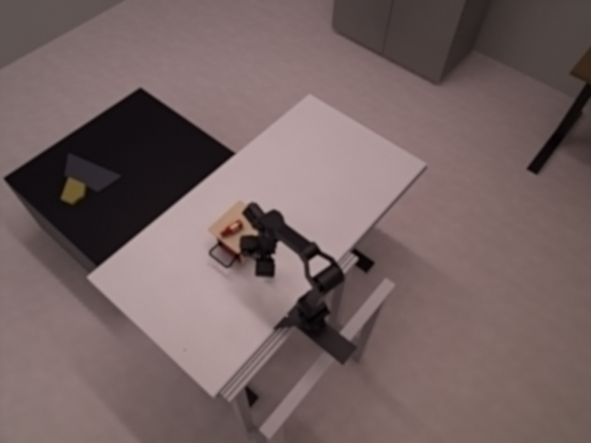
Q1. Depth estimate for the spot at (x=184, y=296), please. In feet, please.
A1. Approximately 5.4ft.

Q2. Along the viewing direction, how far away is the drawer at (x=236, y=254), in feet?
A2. Roughly 5.5ft.

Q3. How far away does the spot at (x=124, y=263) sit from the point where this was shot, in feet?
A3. The depth is 5.6ft.

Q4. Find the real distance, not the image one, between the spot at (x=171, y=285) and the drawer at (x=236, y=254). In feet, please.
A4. About 0.8ft apart.

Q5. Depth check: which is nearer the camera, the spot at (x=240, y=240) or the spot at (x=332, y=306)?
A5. The spot at (x=240, y=240) is closer to the camera.

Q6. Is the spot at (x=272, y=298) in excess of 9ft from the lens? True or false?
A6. False.

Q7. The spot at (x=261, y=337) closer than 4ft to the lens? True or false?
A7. False.

